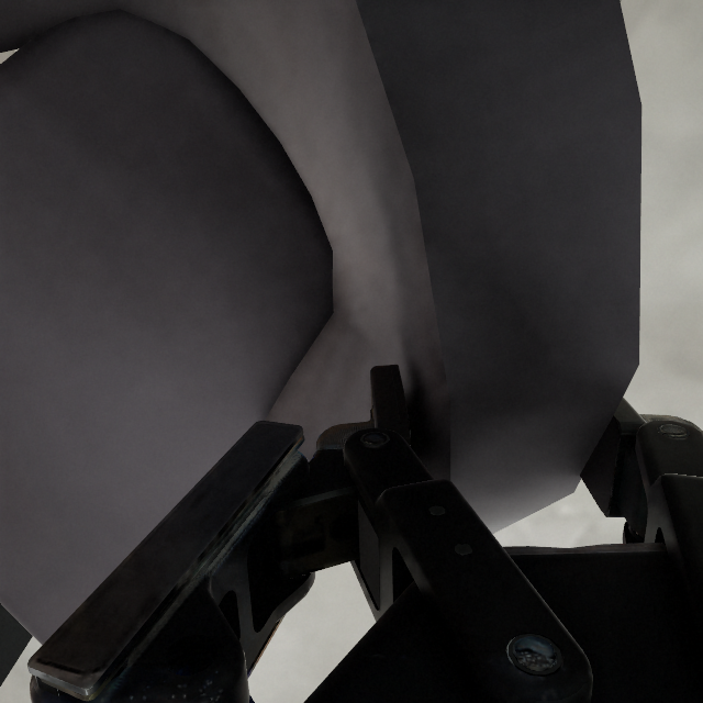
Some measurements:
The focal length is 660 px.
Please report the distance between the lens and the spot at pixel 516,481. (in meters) about 0.15m
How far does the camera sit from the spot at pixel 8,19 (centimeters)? about 40cm
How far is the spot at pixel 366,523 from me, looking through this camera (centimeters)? about 11cm
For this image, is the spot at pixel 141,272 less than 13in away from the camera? no
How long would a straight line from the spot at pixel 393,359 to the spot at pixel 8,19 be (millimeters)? about 365mm
